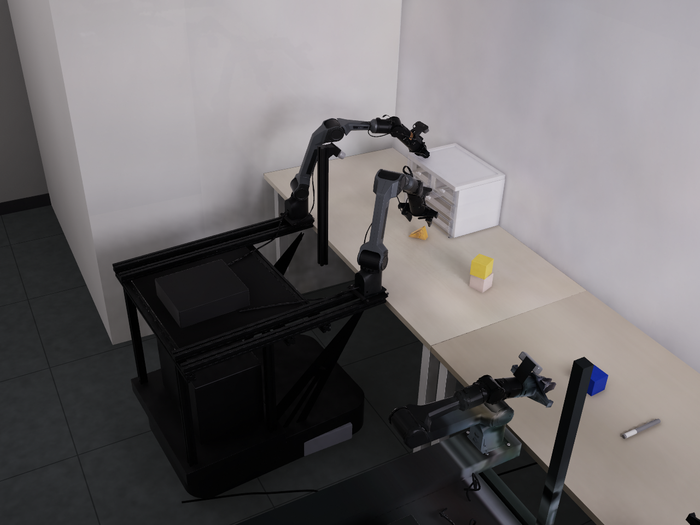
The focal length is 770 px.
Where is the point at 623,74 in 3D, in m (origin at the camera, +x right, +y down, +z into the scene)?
(0.869, -0.598, 2.455)

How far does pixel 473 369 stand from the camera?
246.5 centimetres

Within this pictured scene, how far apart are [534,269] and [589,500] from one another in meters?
1.110

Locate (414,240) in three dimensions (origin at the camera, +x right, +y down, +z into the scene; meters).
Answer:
(0.262, -0.087, 3.124)

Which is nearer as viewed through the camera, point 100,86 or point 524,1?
point 524,1

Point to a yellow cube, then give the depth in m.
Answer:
(479, 269), 2.783 m

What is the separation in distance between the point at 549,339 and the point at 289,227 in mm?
1146

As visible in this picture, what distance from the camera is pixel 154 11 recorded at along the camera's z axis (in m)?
3.006

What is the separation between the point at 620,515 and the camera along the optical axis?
199.6cm

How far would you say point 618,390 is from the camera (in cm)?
239.8

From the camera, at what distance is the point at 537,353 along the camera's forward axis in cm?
254.4

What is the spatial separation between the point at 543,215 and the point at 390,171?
68.9 cm

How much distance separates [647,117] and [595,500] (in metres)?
1.180

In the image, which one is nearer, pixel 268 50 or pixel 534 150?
pixel 534 150

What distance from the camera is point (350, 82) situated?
3.573m

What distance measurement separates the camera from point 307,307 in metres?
2.701

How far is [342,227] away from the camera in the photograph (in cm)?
320.4

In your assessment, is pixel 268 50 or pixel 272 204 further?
pixel 272 204
